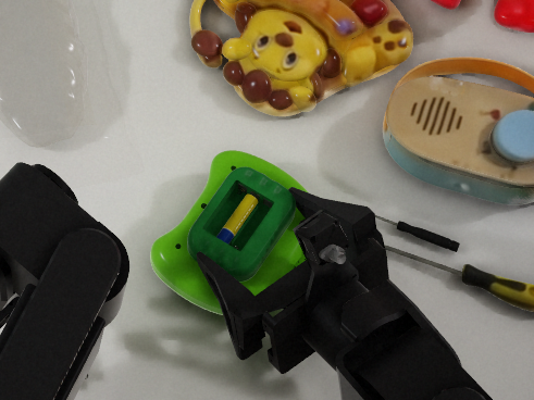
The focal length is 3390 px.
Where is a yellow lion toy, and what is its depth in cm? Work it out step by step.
Pixel: (334, 47)
Endpoints: (199, 58), (407, 58)
Apparent size = 407 - 199 = 208 px
True size ≈ 15.7 cm
Depth = focal length · true size / apparent size = 3390 · 15.7 / 208 = 255.9 cm
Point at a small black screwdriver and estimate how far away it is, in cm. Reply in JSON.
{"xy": [450, 244], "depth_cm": 250.4}
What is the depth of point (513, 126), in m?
2.50
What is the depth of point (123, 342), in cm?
247.4
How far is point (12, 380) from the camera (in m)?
2.15
